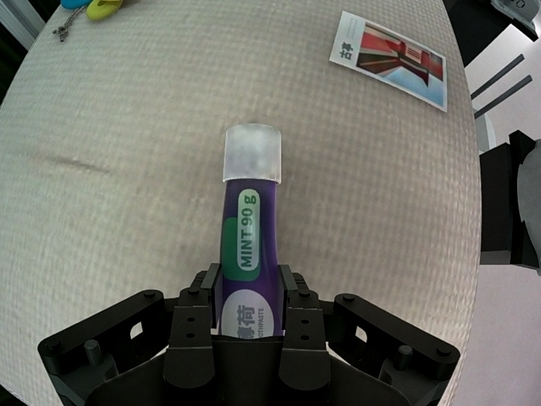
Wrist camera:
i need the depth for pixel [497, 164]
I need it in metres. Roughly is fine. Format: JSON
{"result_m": 0.27}
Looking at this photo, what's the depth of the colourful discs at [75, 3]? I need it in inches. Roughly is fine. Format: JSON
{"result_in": 9}
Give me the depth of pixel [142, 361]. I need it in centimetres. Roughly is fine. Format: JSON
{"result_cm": 9}
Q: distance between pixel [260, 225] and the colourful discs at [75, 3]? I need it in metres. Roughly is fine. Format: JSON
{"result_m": 0.42}
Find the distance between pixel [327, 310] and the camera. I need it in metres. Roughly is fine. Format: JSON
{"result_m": 0.11}
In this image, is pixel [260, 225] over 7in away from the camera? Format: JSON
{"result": false}
